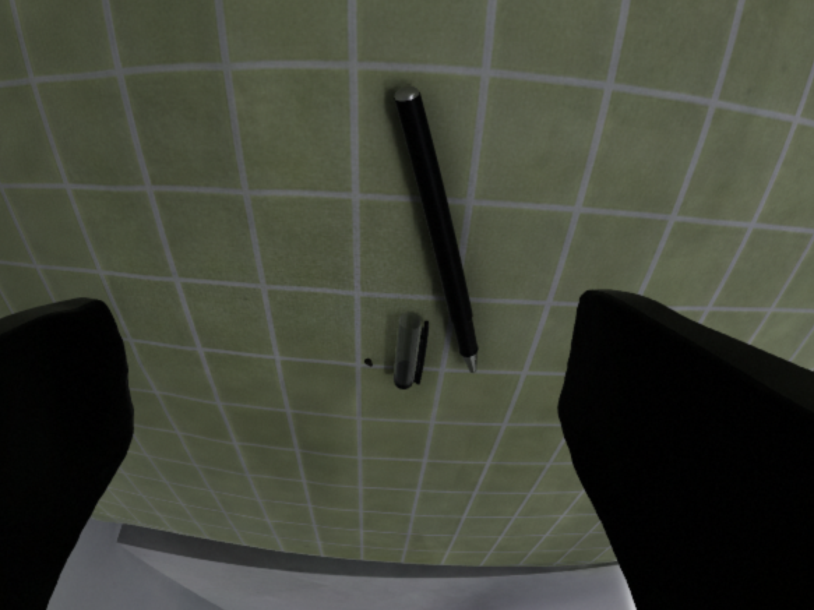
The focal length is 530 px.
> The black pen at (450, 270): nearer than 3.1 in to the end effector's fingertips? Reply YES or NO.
NO.
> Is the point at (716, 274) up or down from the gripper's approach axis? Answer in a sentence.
The gripper should go down.
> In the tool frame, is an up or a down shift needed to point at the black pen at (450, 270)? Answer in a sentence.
It's down in the gripper's frame.
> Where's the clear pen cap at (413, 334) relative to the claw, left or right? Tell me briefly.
Hmm, right.
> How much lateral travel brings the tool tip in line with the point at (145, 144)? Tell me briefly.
Close to 2.9 in left.
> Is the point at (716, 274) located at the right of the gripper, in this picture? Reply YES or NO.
YES.
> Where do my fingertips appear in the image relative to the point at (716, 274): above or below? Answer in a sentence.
The fingertips appear below the point at (716, 274) in the image.
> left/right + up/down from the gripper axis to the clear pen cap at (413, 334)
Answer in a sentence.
Move 0.9 in right and 2.4 in down.
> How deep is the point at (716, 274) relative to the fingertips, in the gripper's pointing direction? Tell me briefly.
4.3 in.
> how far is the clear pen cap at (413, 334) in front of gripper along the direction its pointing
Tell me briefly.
4.9 in or so.
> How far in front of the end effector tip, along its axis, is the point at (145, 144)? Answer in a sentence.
That'd be 4.5 in.
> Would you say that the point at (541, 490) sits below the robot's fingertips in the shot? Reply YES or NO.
YES.
